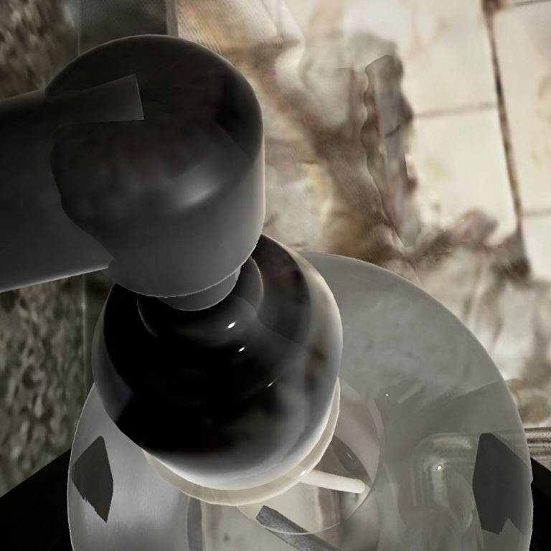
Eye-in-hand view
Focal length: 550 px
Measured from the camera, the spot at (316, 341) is 5.6 centimeters away.
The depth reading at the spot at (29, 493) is 8.2 centimeters.
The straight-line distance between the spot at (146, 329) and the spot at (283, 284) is 1.4 centimeters.
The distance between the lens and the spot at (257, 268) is 5.3 centimeters.
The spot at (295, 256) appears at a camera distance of 6.1 centimeters.
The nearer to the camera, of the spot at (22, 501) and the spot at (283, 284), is the spot at (283, 284).
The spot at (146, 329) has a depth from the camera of 5.4 centimeters.
